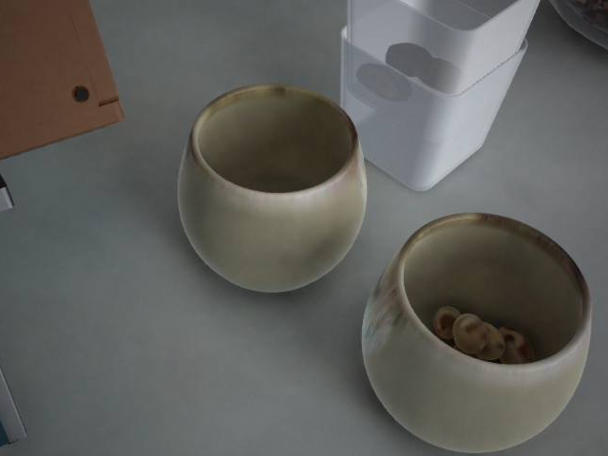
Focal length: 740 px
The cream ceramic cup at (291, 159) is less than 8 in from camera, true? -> no
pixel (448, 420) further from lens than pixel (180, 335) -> no
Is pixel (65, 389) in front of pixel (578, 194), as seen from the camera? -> yes
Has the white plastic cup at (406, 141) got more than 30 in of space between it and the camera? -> no
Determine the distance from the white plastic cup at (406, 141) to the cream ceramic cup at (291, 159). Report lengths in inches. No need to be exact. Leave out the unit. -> 2
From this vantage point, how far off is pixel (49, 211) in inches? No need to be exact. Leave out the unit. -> 13
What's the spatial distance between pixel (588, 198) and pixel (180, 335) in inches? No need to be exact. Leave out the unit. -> 8
